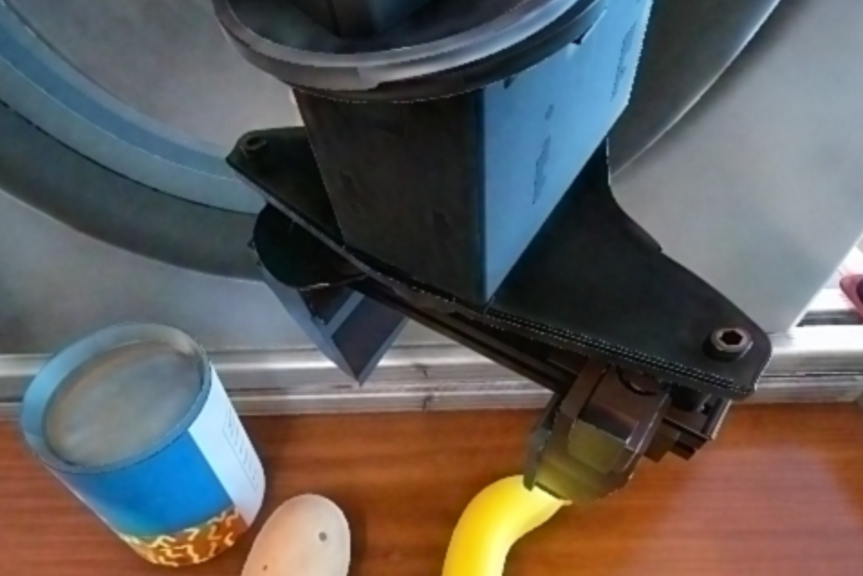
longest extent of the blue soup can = 0.10 meters
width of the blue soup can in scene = 0.06 meters
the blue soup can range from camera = 0.19 meters
